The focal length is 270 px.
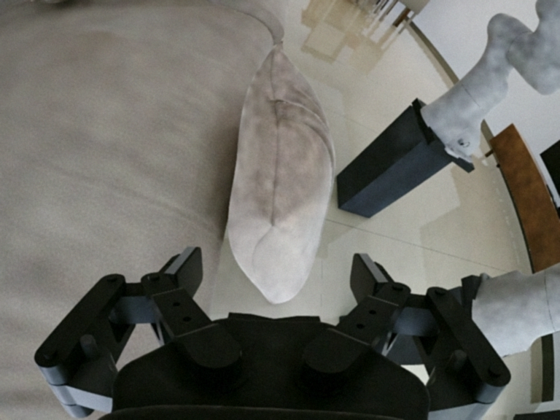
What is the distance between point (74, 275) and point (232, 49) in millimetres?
455

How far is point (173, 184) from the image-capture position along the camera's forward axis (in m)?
0.28

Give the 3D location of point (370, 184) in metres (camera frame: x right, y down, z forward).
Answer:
(0.269, -0.077, 0.754)

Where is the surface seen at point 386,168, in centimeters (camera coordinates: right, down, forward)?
(29.7, -11.7, 69.2)

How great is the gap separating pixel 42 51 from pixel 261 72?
37.2 cm

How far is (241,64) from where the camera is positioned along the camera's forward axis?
0.44 meters

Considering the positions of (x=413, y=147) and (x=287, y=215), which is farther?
(x=413, y=147)

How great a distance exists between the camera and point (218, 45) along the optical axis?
1.383 ft

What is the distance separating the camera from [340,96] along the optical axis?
1.25m

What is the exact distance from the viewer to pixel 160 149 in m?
0.28

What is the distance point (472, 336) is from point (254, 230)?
0.605 ft

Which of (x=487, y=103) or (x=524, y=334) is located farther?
(x=487, y=103)

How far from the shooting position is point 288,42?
1.33 m

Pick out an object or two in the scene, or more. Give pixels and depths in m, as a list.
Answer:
- beige pillow (264, 204): 0.192 m

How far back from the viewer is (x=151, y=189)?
26.0 cm

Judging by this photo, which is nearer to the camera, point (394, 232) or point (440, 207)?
point (394, 232)

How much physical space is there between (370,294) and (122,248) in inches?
8.74

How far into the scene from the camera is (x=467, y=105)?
0.48 meters
